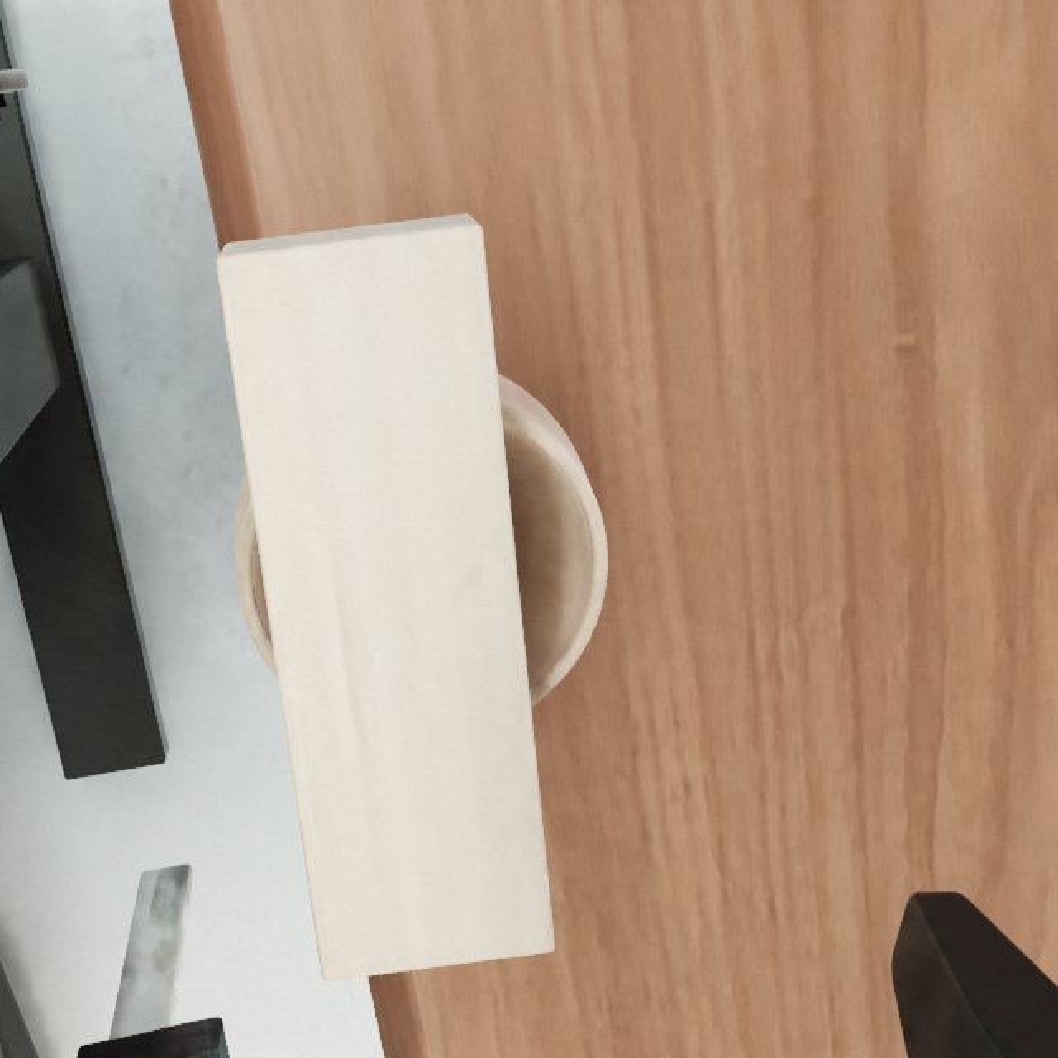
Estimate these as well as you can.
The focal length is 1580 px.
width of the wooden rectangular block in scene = 2.9 centimetres.
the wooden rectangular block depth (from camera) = 17.6 centimetres.
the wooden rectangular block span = 9.0 centimetres.
